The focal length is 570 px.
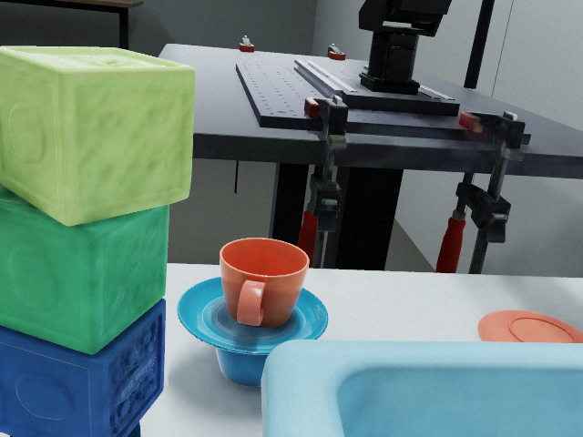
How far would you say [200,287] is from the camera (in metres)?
0.392

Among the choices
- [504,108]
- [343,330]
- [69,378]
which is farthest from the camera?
[504,108]

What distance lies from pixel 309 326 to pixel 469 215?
1.596 metres

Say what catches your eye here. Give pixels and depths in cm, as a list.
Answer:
- orange cup (250, 268): 39.3 cm
- light green block (96, 162): 19.4 cm

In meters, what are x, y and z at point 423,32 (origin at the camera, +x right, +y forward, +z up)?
(0.161, 0.694, 0.229)

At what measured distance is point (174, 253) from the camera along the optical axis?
202.2 centimetres

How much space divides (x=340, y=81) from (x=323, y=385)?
581 mm

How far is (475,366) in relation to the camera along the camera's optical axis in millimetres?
254

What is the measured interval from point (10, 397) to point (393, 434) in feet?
0.550

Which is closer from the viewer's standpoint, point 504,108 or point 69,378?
point 69,378

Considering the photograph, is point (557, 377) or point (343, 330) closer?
point (557, 377)

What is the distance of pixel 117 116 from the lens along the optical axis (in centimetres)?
19.4

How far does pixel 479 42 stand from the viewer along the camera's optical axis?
104.8 centimetres

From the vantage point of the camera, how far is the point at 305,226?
0.643 meters

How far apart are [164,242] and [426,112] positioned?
1.646 ft

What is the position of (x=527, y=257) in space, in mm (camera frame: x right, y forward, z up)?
(630, 1509, -103)

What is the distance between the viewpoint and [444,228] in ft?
6.700

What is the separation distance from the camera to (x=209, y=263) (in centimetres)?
197.7
